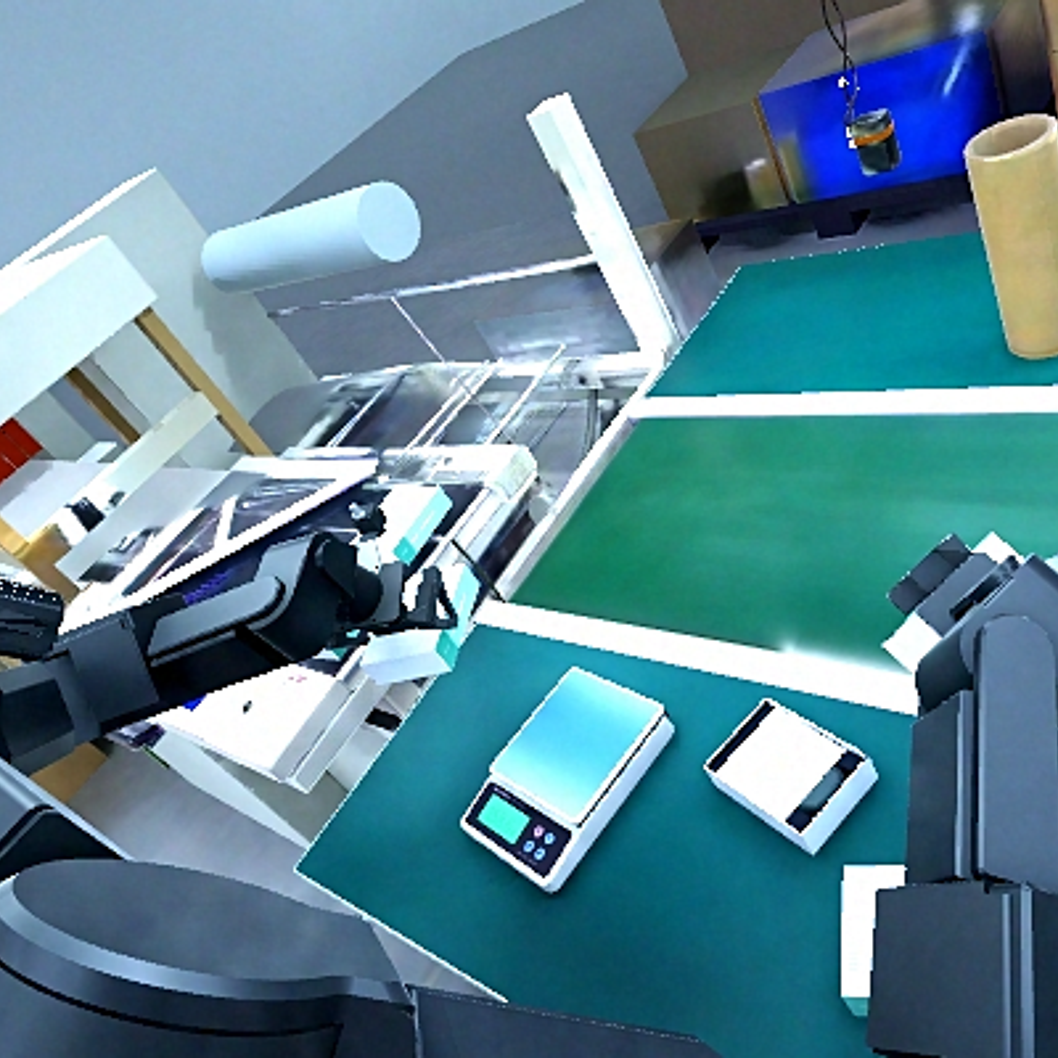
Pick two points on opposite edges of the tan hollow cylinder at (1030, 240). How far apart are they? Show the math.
Actual size ≈ 27.2 cm
Opposite edges: (1007, 121), (1054, 356)
Size in the image = √((1054 − 1007)² + (356 − 121)²) = 240 px
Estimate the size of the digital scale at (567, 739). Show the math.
Actual size ≈ 20.8 cm
Opposite edges: (502, 857), (626, 690)
Size in the image = √((626 − 502)² + (857 − 690)²) = 208 px
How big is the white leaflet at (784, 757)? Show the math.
Actual size ≈ 8.4 cm
Opposite edges: (748, 798), (809, 730)
Size in the image = √((809 − 748)² + (798 − 730)²) = 91 px
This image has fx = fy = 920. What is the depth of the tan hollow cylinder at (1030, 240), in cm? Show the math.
Depth = focal length × actual size / size in the image = 920 × 27.2 / 240 = 104.3 cm
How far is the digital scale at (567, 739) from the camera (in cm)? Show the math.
Depth = focal length × actual size / size in the image = 920 × 20.8 / 208 = 92.0 cm
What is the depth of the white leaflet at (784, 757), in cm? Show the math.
Depth = focal length × actual size / size in the image = 920 × 8.4 / 91 = 84.9 cm
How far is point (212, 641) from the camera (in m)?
0.822
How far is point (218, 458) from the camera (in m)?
2.215
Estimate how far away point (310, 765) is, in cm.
113.2
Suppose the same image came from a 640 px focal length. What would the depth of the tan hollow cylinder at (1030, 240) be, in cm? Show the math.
Depth = focal length × actual size / size in the image = 640 × 27.2 / 240 = 72.5 cm
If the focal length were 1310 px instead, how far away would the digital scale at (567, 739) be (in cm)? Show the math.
Depth = focal length × actual size / size in the image = 1310 × 20.8 / 208 = 131.0 cm
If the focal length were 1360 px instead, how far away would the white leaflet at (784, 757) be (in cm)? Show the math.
Depth = focal length × actual size / size in the image = 1360 × 8.4 / 91 = 125.5 cm
